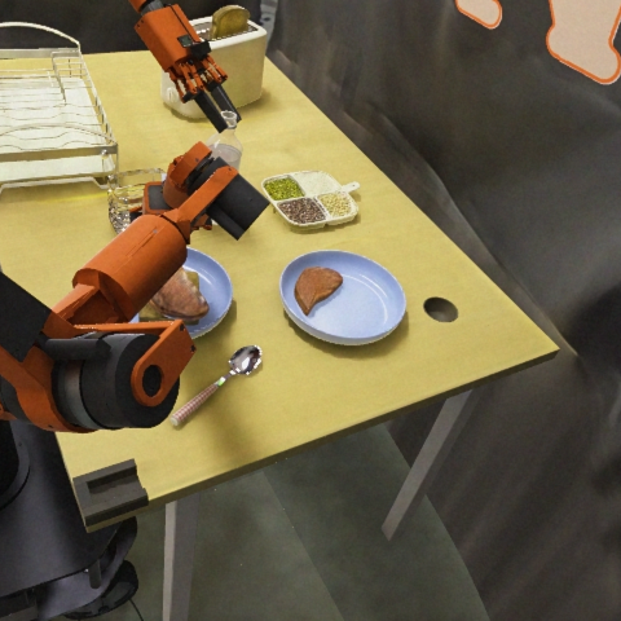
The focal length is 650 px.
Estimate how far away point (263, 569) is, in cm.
151.0
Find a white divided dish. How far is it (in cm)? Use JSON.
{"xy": [348, 188], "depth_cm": 131.2}
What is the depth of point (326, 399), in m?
0.946
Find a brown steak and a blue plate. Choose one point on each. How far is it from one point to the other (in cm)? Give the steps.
Brown steak: pixel (316, 277), depth ≈ 109.9 cm
Blue plate: pixel (374, 302), depth ≈ 110.6 cm
Offset in the image plane ≈ 10.7 cm
Depth offset = 110.6 − 109.9 = 0.7 cm
Total distance = √(offset in the image plane² + depth offset²) = √(10.7² + 0.7²) = 10.7 cm
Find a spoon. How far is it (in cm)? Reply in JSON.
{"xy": [250, 356], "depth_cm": 97.2}
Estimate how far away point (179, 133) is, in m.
1.406
